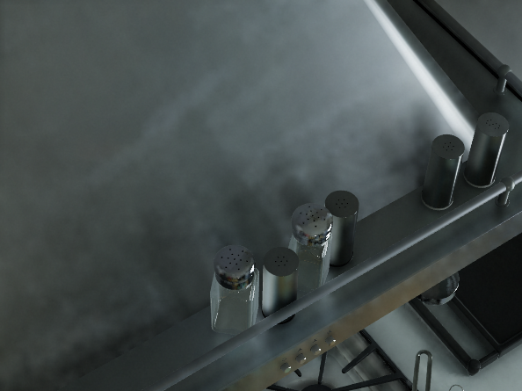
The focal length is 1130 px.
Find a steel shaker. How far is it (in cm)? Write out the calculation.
Location: (438, 190)
Endpoints: (427, 168), (457, 175)
Size in pixels = √((457 − 427)² + (175 − 168)²) = 31 px
Actual size ≈ 3.0 cm
Distance = focal length × actual size ÷ size in pixels = 1130 × 3.0 ÷ 31 = 109.4 cm
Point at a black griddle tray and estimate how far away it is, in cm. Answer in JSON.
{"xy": [488, 300], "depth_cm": 201.5}
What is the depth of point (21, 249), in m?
0.934
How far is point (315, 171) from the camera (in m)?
1.076
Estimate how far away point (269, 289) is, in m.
1.009
